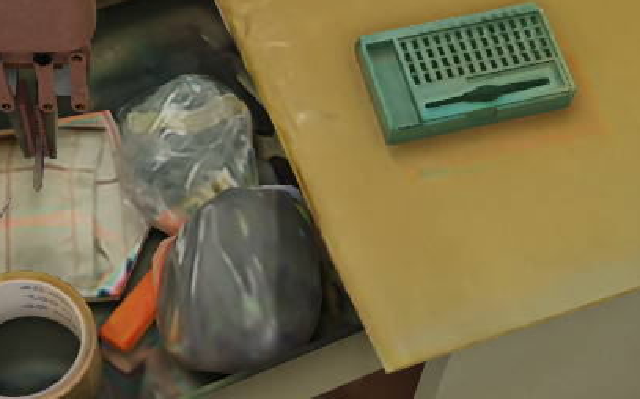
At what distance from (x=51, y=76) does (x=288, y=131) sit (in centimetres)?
14.6

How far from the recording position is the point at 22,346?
87.5cm

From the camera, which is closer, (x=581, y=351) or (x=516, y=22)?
(x=516, y=22)

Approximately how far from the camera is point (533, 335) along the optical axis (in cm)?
86.4

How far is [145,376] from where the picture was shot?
870 mm

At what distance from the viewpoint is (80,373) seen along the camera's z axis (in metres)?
0.817

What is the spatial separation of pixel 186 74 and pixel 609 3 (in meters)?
0.298

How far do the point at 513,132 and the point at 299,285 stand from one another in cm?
16.3

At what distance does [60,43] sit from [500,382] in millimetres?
374

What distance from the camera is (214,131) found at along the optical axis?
3.085ft

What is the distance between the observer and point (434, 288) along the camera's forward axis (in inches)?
31.12

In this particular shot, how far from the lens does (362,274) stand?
791 mm

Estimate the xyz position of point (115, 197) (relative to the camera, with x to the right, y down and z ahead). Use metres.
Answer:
(-0.134, -0.002, 0.913)

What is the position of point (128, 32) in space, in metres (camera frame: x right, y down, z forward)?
(-0.138, -0.120, 1.003)

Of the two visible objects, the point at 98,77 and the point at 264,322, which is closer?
the point at 264,322

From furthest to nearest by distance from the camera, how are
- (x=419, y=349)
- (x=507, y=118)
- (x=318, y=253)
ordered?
(x=318, y=253), (x=507, y=118), (x=419, y=349)

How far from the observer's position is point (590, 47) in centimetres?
87.7
